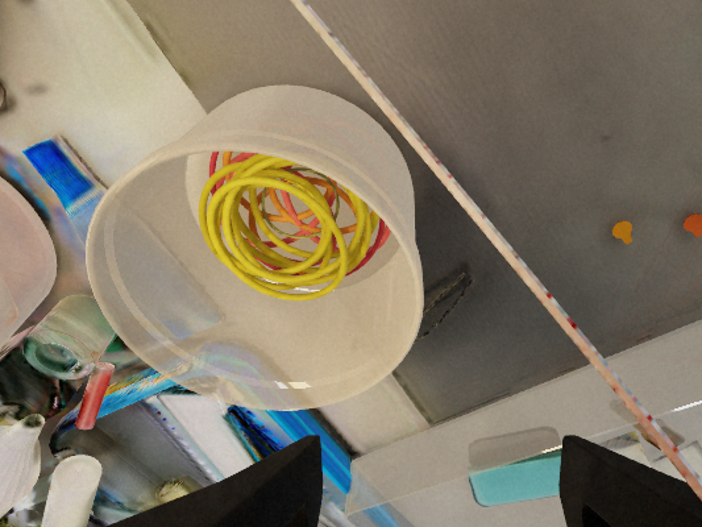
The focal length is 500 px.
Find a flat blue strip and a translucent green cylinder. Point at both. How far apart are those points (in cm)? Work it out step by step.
Flat blue strip: pixel (81, 198), depth ≈ 13.9 cm
Translucent green cylinder: pixel (55, 352), depth ≈ 15.8 cm
Difference in the image plane ≈ 5.0 cm
Depth difference = 15.8 - 13.9 = 1.9 cm
Total distance = √(difference in the image plane² + depth difference²) = √(5.0² + 1.9²) = 5.3 cm
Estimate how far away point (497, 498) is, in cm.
21.1
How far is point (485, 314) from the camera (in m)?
0.17
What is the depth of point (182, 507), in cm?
6.1
